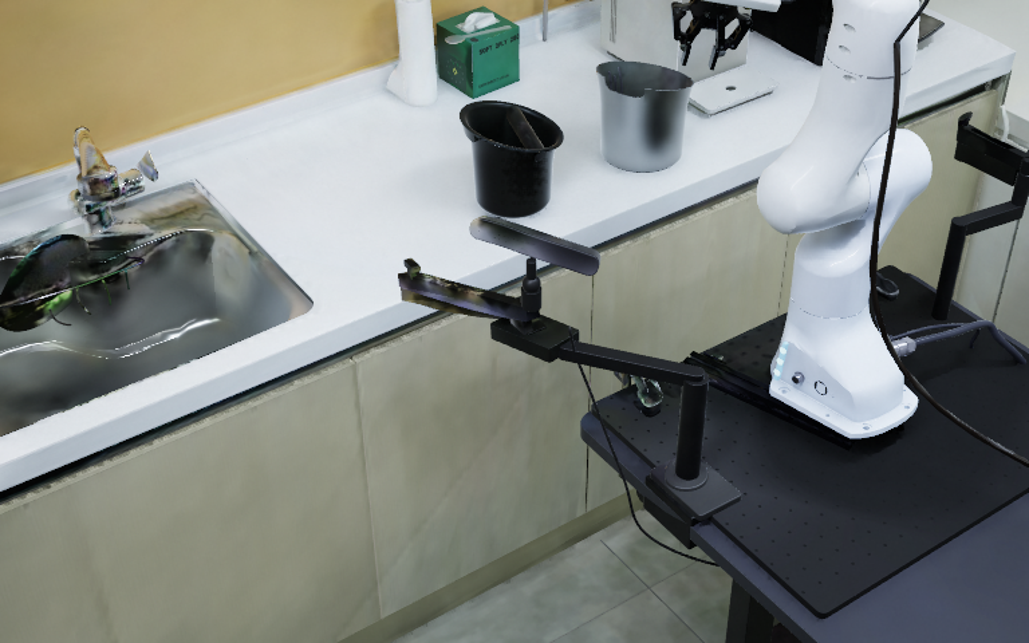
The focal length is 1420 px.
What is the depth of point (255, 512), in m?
2.272
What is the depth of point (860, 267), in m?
1.957
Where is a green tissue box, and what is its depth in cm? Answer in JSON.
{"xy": [492, 54], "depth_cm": 268.0}
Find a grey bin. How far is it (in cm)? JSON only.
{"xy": [637, 91], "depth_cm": 255.7}
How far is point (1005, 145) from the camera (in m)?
2.213
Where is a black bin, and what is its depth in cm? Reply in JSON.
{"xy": [527, 133], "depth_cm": 233.0}
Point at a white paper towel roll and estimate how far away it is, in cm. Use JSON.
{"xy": [417, 62], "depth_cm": 262.6}
